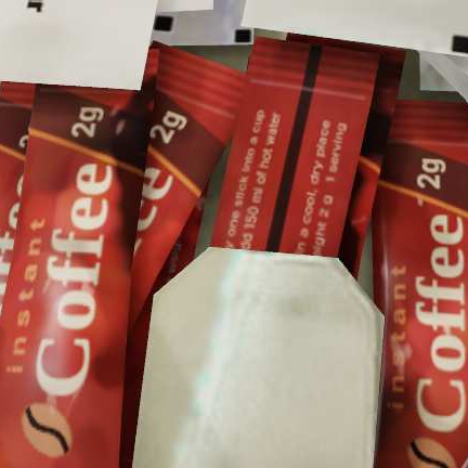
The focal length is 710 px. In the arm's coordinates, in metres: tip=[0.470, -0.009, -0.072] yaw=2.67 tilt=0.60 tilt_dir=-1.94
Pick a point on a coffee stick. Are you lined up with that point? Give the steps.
Coffee stick: at (287, 194)
Spot straight below the gripper: (267, 306)
Offset right in the picture ≈ 0.003 m
Offset up in the picture ≈ 0.023 m
Picture right, in the arm's axes = (cos(yaw), sin(yaw)) = (cos(2.67), sin(2.67)) = (-0.891, 0.454)
Picture up, in the arm's axes = (-sin(yaw), cos(yaw)) = (-0.454, -0.891)
Move = offset right * picture right + offset up * picture up = 0.003 * (-0.891, 0.454) + 0.023 * (-0.454, -0.891) = (-0.013, -0.019) m
New position = tip + move = (0.470, -0.009) + (-0.013, -0.019) = (0.457, -0.028) m
Distance to move = sqrt((-0.013)^2 + (-0.019)^2) = 0.023 m
Lined up (within 0.02 m)? 0.023 >= 0.02, so no
